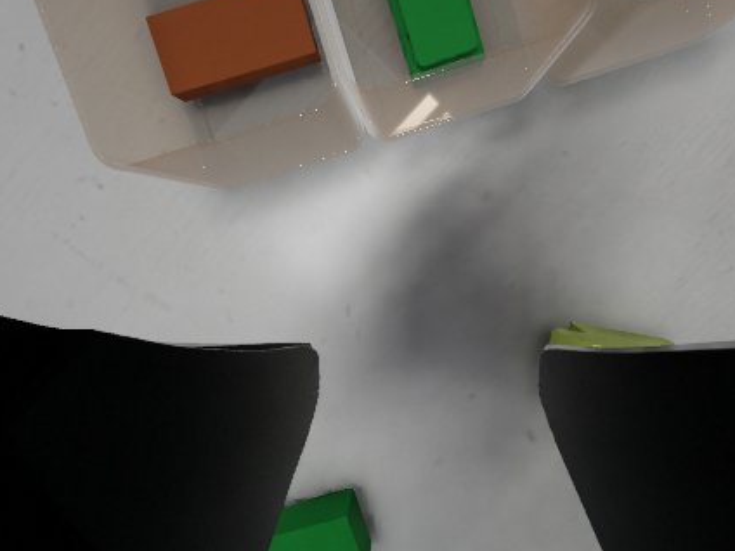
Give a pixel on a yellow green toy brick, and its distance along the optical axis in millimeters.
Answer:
(585, 330), 159 millimeters

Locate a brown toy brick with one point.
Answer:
(243, 18)

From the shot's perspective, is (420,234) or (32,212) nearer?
(420,234)

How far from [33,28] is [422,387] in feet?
0.81

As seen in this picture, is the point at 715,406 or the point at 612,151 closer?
the point at 715,406

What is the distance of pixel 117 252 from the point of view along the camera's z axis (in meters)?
0.20

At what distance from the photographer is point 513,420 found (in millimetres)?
183

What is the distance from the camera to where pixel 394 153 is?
0.567ft

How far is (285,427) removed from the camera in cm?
7.3

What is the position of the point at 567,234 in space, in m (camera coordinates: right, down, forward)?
(0.097, -0.020, 0.167)

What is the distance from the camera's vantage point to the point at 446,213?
0.568 feet

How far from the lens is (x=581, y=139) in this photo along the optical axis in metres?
0.16

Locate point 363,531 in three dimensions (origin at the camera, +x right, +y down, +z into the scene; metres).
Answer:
(0.000, 0.127, 0.189)

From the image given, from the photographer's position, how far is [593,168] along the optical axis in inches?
6.34

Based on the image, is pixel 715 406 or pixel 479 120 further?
pixel 479 120

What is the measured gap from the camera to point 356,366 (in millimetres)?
190

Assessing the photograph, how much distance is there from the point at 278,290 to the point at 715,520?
0.571 feet

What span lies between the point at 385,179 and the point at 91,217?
0.470ft

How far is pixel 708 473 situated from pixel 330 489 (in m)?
0.20
